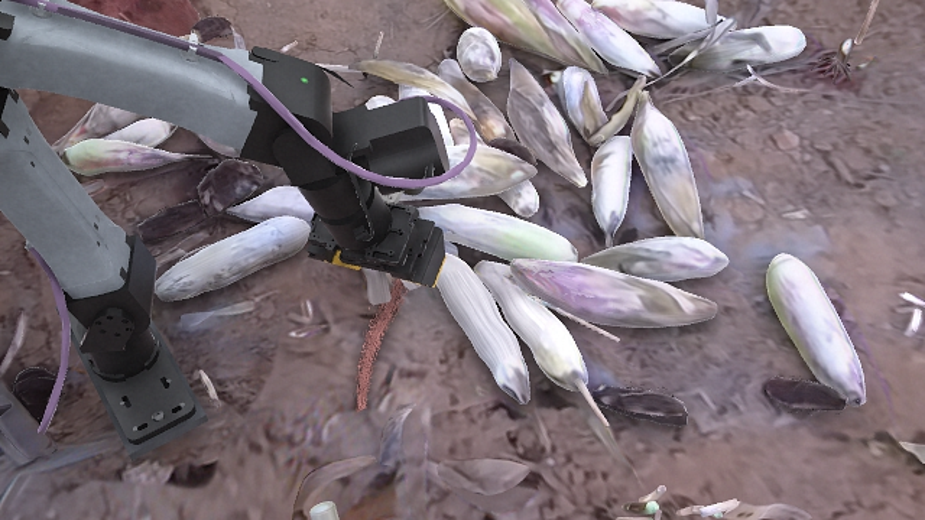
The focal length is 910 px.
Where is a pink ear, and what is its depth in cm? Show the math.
Location: (620, 291)
Opposite edges: (514, 276), (706, 320)
Size in pixels = √((706 − 514)² + (320 − 276)²) = 197 px
Physical size ≈ 23.5 cm
Depth = focal length × physical size ÷ size in pixels = 910 × 23.5 ÷ 197 = 108.6 cm
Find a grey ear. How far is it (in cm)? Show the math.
Location: (675, 188)
Opposite edges: (644, 177), (688, 158)
Size in pixels = √((688 − 644)² + (177 − 158)²) = 48 px
Physical size ≈ 5.9 cm
Depth = focal length × physical size ÷ size in pixels = 910 × 5.9 ÷ 48 = 111.9 cm
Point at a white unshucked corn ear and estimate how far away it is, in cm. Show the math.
Location: (257, 253)
Opposite edges: (223, 239), (241, 278)
Size in pixels = √((241 − 223)² + (278 − 239)²) = 43 px
Physical size ≈ 5.0 cm
Depth = focal length × physical size ÷ size in pixels = 910 × 5.0 ÷ 43 = 105.8 cm
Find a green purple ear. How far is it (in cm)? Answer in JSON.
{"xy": [143, 158], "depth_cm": 118.1}
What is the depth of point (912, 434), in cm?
101.2
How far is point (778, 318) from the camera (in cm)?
111.2
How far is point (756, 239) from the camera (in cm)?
117.6
